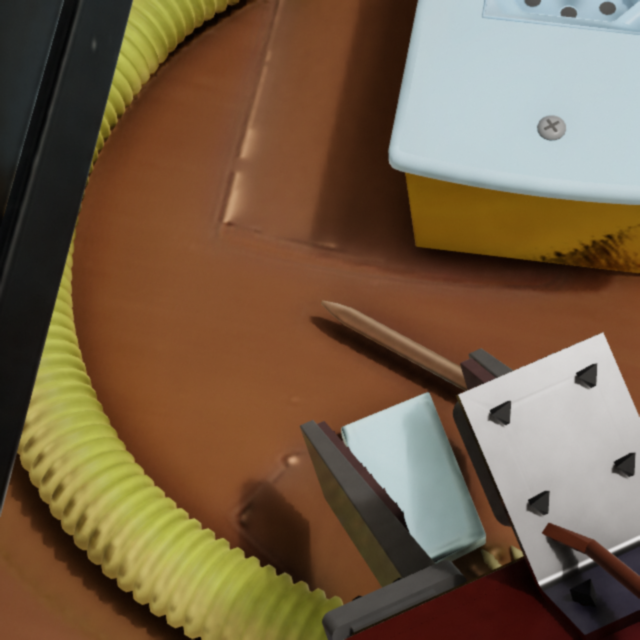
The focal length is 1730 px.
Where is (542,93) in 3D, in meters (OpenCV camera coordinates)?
(0.054, -0.055, 0.422)

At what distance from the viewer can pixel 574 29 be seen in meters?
0.431

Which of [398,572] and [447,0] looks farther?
[447,0]

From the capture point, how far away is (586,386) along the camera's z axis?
28.8 centimetres

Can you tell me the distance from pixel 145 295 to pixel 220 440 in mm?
48

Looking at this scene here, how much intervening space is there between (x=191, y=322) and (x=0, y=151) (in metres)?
0.222

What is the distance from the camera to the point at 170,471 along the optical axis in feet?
1.431

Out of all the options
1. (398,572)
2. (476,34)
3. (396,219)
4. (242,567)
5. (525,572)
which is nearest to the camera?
(525,572)

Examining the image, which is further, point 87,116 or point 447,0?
point 447,0

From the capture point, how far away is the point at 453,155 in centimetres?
41.5

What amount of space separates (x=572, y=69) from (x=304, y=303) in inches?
3.66

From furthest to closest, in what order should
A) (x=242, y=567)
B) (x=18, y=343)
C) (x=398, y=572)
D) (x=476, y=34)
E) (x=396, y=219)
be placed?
(x=396, y=219) → (x=476, y=34) → (x=242, y=567) → (x=398, y=572) → (x=18, y=343)

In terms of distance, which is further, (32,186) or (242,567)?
(242,567)

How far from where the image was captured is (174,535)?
40.3 centimetres

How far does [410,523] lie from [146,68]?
0.493 ft

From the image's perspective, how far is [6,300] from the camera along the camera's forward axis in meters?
0.237

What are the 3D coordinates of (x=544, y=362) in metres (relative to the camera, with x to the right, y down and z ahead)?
(0.037, 0.007, 0.288)

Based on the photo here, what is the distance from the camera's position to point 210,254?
467mm

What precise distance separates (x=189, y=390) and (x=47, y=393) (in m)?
0.041

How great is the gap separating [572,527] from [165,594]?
0.467ft

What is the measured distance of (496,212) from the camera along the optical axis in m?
0.438

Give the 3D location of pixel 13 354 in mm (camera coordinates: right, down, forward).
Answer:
(-42, 5, 240)

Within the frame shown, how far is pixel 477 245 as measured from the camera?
45.6 centimetres
